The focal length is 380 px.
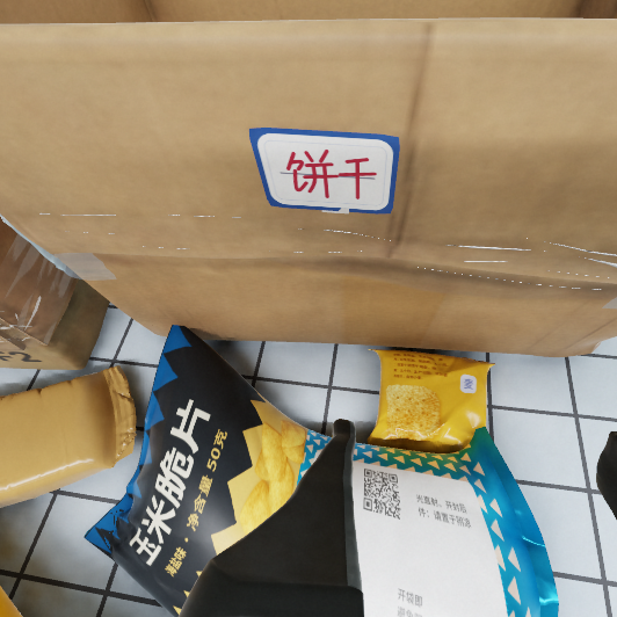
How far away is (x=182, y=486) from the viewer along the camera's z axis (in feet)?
0.573

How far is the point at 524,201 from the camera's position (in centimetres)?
10.8

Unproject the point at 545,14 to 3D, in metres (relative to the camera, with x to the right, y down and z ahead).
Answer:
(0.141, -0.174, 0.224)

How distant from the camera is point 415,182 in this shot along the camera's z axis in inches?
4.22

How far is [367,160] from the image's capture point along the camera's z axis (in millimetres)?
101

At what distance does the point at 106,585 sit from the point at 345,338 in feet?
0.587

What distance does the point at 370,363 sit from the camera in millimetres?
239

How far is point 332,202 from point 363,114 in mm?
30

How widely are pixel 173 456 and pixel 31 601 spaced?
10.6 centimetres

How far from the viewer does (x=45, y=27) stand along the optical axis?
0.085 meters

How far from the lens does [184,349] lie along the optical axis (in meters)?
0.216

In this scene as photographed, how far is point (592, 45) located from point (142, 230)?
0.135 meters

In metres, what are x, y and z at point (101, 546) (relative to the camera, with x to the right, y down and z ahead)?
(-0.108, 0.125, 0.196)

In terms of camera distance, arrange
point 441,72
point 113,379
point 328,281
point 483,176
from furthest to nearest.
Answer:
point 113,379 > point 328,281 > point 483,176 > point 441,72

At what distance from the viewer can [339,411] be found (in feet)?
0.739

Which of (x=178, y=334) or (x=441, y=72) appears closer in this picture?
(x=441, y=72)

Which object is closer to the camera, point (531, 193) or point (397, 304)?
point (531, 193)
